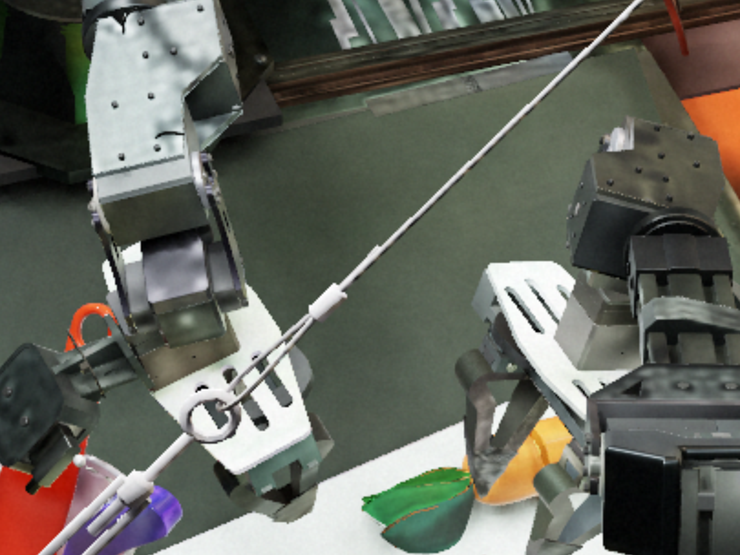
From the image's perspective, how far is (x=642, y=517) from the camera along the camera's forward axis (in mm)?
1588

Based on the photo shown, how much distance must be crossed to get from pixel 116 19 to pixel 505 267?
275mm

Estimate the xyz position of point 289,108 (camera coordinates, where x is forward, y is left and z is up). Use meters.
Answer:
(2.401, 0.048, 0.100)

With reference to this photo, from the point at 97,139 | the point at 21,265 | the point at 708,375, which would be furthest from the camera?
the point at 21,265

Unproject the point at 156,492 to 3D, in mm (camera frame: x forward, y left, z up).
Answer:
(1928, 102, -102)

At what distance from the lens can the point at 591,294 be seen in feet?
6.410

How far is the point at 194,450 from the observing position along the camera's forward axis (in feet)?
7.168

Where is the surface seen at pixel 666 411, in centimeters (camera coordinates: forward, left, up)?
(167.1, -12.2, -5.5)

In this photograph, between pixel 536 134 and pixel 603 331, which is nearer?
pixel 603 331

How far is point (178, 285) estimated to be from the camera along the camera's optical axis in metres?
1.817

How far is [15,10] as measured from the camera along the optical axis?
2306 millimetres

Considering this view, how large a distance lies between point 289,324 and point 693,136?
41.7 centimetres

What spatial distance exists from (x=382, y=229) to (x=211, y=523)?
0.834ft

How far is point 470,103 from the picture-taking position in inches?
94.76

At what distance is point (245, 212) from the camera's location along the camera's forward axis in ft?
7.643

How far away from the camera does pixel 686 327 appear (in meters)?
1.735

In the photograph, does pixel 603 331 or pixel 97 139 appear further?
pixel 603 331

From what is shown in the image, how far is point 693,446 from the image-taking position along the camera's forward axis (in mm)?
1596

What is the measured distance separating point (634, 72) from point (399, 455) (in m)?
0.366

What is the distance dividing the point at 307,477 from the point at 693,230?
0.236 meters

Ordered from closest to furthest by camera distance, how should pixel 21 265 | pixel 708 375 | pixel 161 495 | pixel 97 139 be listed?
pixel 708 375 < pixel 97 139 < pixel 161 495 < pixel 21 265

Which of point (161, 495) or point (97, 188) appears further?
point (161, 495)

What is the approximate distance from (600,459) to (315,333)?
0.623m
